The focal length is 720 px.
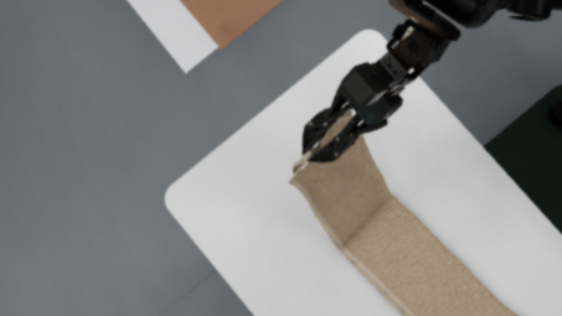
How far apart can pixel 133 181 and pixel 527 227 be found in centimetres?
131.6

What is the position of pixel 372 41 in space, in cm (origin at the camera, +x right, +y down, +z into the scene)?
(20.1, -25.4, 157.8)

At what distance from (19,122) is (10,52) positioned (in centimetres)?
24.2

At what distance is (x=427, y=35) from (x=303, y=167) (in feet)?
1.001

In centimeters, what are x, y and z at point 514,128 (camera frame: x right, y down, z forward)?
(65.1, -8.3, 200.9)

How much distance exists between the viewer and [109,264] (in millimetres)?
2316

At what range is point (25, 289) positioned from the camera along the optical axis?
231.7cm

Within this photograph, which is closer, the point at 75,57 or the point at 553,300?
the point at 553,300

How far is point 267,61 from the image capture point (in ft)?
7.861

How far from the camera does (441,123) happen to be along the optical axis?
1.541 meters

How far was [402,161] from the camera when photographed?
1.530 m

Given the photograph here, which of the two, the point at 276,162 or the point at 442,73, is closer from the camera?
the point at 276,162

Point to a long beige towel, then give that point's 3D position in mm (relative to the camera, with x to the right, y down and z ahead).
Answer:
(365, 200), at (169, 84, 1441)

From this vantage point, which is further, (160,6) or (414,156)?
(160,6)

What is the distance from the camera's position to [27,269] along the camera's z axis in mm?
2327

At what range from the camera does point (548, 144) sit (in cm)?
199.8

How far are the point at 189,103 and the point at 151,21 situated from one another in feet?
1.019

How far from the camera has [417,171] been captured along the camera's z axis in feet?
5.005
